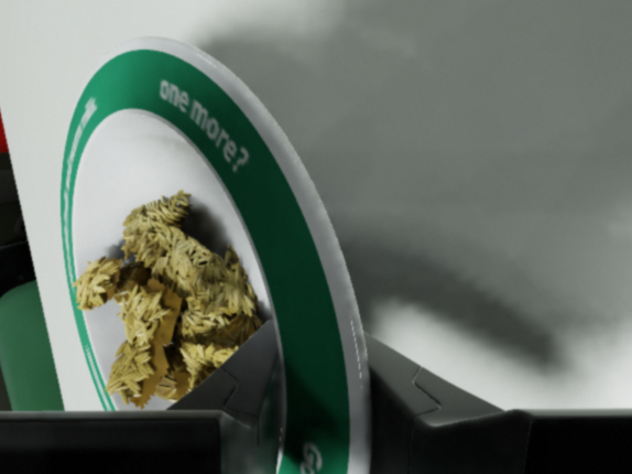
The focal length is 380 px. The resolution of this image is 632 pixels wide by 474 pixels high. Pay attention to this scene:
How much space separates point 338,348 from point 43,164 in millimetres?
350

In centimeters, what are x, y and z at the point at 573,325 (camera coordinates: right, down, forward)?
(6.1, 2.1, 10.1)

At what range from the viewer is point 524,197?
0.333ft

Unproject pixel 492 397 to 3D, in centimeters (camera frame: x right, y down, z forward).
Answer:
(4.9, 4.5, 11.6)

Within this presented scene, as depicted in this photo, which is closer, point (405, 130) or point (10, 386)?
point (405, 130)

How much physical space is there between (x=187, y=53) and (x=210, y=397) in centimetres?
7.4

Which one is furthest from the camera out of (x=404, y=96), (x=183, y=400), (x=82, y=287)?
(x=82, y=287)

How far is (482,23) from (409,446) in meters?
0.097

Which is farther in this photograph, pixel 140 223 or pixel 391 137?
pixel 140 223

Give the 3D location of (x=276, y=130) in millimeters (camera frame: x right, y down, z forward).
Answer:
(-8, -21, 73)

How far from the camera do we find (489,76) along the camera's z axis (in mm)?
100

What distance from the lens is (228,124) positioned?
0.260 ft

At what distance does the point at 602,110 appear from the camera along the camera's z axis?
0.089 m

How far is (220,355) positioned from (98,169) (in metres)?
0.086

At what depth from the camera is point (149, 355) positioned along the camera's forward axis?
14.0 cm

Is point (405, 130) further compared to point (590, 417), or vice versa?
point (405, 130)

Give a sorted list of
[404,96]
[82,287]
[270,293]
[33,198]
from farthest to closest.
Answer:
[33,198] → [82,287] → [404,96] → [270,293]

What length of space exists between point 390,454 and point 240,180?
0.188 feet

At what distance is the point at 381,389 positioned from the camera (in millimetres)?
70

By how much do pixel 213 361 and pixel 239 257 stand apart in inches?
1.62

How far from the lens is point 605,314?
0.318 feet

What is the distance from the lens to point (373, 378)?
2.90 inches

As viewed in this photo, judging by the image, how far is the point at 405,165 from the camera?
118 mm
